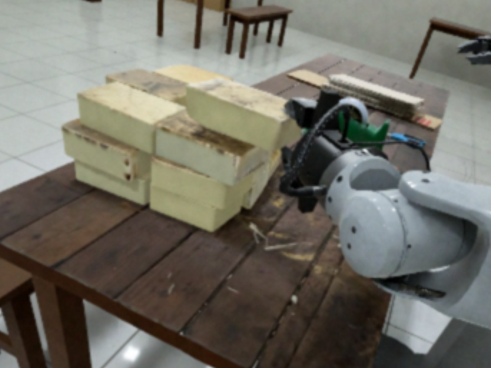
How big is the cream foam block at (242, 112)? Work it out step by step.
Physical span ≈ 16.5 cm
Opposite edges: (186, 91), (300, 134)
Span in the image = √((300 - 186)² + (134 - 91)²) = 122 px
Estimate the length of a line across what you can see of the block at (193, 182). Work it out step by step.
Physical span ≈ 14.8 cm
Opposite edges: (151, 175), (246, 192)
Span in the image = √((246 - 151)² + (192 - 175)²) = 97 px
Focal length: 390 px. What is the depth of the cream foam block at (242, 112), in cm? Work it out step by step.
Depth = focal length × physical span / span in the image = 390 × 16.5 / 122 = 52.7 cm
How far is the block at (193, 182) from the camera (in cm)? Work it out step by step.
Depth = focal length × physical span / span in the image = 390 × 14.8 / 97 = 59.5 cm
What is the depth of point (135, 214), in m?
0.634
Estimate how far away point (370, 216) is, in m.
0.311
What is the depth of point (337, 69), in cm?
170.2
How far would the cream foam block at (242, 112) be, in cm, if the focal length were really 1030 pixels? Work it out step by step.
Depth = focal length × physical span / span in the image = 1030 × 16.5 / 122 = 139.3 cm
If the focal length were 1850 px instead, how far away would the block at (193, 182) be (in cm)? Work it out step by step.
Depth = focal length × physical span / span in the image = 1850 × 14.8 / 97 = 282.3 cm
